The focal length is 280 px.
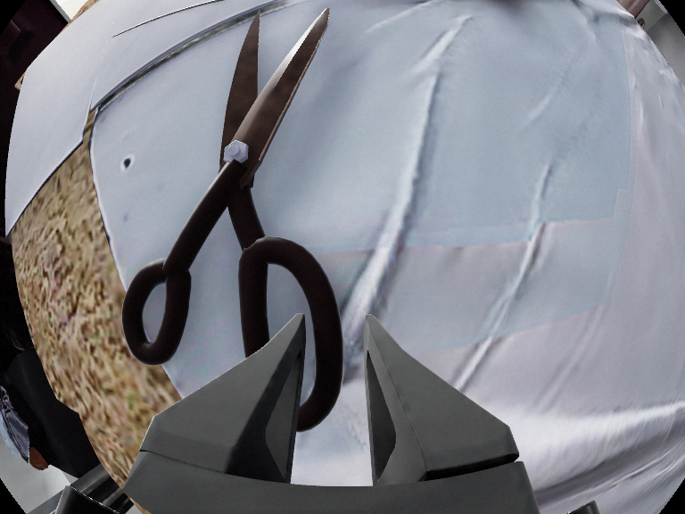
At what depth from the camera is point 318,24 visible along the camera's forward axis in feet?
0.430

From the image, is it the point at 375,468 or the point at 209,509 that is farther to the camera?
the point at 375,468

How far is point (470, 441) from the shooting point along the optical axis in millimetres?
38

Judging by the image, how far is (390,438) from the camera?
0.081m

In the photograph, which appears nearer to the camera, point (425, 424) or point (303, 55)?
point (425, 424)

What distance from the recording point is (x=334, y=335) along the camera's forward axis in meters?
0.111

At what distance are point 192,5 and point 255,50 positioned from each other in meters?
0.108

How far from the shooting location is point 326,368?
10.9cm

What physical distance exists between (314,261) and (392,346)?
2.01 inches

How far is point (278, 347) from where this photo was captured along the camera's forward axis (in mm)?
77

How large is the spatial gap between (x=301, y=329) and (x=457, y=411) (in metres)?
0.065

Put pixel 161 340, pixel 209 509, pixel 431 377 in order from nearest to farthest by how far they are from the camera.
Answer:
pixel 209 509 → pixel 431 377 → pixel 161 340

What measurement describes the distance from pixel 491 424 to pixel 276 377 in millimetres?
50

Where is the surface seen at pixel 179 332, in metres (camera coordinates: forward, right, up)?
(0.114, -0.077, -0.035)

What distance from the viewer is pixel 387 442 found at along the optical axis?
8.0cm

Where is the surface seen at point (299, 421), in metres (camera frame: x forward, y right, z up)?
(0.107, -0.019, -0.071)

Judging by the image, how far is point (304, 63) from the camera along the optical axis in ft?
0.414
